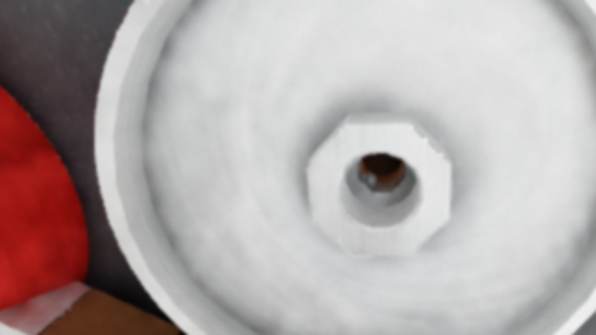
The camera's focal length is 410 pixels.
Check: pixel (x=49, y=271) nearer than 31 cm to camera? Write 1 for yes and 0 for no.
1
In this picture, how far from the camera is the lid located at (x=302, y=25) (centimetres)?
Estimated at 9.0 cm.
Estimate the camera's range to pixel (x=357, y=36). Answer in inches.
Looks like 3.5 in.
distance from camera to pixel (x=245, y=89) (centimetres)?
Depth: 9.8 cm.
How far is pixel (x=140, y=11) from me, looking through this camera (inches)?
It's roughly 3.3 in from the lens.
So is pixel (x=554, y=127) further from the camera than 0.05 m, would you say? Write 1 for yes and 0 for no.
1
